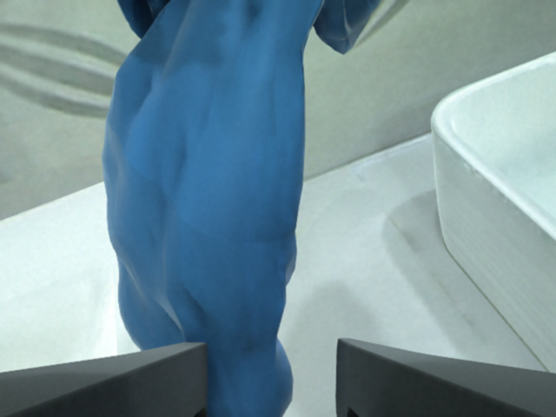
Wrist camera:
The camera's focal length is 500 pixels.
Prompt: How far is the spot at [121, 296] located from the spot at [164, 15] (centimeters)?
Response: 5.8

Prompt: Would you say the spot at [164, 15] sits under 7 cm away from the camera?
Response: no

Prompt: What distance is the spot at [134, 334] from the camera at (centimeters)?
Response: 9.9

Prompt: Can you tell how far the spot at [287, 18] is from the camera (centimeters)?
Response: 8.3

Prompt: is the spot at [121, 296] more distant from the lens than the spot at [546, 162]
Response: no

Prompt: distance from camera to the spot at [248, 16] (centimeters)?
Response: 8.7

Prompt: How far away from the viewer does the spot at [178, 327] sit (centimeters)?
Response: 8.9

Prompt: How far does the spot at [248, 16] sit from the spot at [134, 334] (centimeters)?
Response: 6.4

